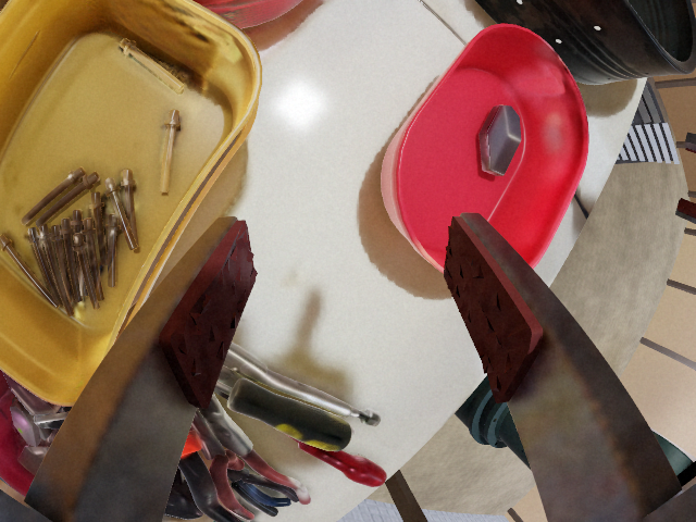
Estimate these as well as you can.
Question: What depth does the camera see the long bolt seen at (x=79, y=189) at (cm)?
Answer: Roughly 13.5 cm

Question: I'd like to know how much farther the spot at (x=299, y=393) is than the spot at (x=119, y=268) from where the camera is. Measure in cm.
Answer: Roughly 7.2 cm

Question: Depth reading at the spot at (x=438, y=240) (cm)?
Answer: Roughly 24.3 cm

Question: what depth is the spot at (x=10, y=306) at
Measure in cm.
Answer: Roughly 11.1 cm

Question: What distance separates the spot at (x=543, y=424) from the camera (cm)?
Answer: Roughly 3.3 cm

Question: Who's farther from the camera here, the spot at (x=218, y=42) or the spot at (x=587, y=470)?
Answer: The spot at (x=218, y=42)

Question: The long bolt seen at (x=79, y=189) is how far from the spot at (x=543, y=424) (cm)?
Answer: Roughly 22.0 cm

